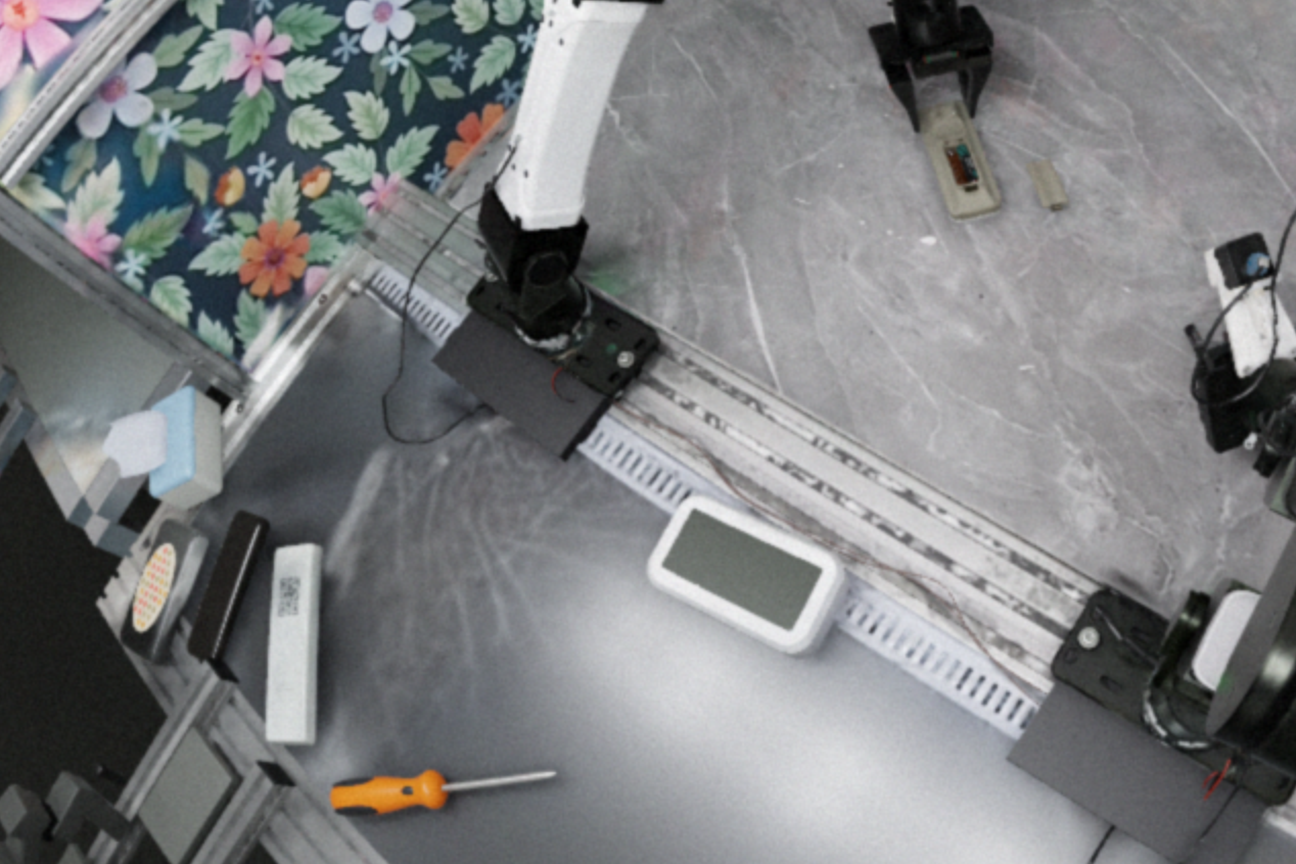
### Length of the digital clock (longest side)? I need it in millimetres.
140

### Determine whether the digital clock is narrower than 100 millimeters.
Yes.

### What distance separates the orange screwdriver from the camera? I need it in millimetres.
644

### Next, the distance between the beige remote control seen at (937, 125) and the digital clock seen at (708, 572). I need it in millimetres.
456

